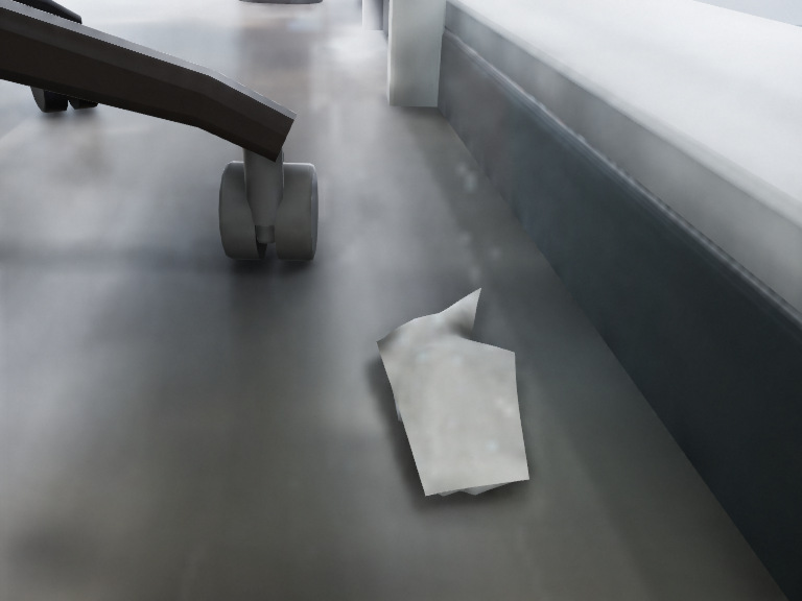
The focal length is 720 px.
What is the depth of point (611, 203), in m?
0.33
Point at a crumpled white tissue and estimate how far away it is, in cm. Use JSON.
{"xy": [474, 452], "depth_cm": 24.8}
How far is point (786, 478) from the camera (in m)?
0.22
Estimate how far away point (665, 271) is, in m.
0.28
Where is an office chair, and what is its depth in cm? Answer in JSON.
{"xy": [65, 45], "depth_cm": 32.5}
